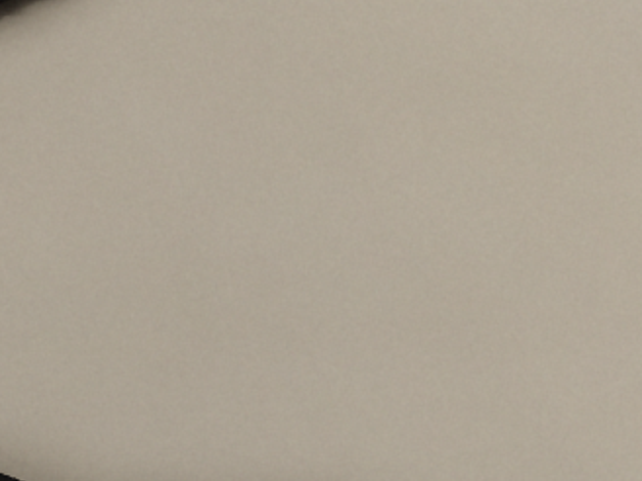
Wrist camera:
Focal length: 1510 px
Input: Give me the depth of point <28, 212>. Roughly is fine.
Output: ~19 centimeters
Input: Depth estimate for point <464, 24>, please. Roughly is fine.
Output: ~23 centimeters
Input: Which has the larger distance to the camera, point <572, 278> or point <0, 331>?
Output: Point <572, 278>
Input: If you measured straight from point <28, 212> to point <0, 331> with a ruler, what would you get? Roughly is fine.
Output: ~2 centimeters
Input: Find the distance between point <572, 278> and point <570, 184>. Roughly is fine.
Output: ~2 centimeters
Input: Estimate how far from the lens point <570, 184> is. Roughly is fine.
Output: ~21 centimeters
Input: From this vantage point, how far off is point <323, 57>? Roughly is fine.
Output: ~22 centimeters
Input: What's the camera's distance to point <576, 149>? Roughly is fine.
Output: ~22 centimeters
